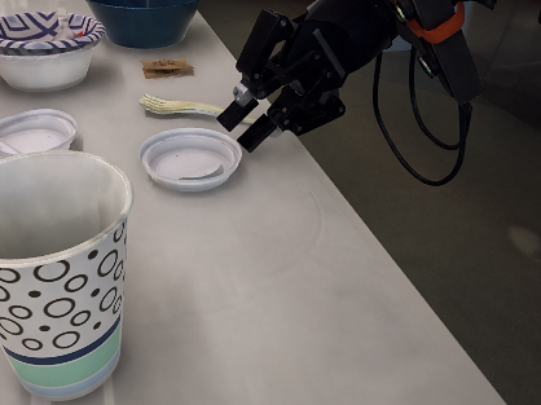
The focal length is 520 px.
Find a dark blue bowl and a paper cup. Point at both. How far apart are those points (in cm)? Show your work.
Dark blue bowl: pixel (130, 14), depth ~ 69.3 cm
Paper cup: pixel (27, 272), depth ~ 21.2 cm
Offset in the image plane ~ 25.6 cm
Depth offset = 69.3 - 21.2 = 48.1 cm
Total distance = sqrt(offset in the image plane**2 + depth offset**2) = sqrt(25.6**2 + 48.1**2) = 54.5 cm
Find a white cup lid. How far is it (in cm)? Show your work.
Location: (215, 158)
Edges: (140, 159), (240, 159)
Apparent size = 240 - 140 = 100 px
Real size ~ 9.1 cm
Distance from the camera = focal length * real size / apparent size = 520 * 9.1 / 100 = 47.3 cm
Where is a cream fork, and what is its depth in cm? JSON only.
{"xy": [163, 104], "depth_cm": 57.9}
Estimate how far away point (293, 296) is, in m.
0.346
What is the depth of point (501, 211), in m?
1.873
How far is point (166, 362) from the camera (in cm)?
30.2
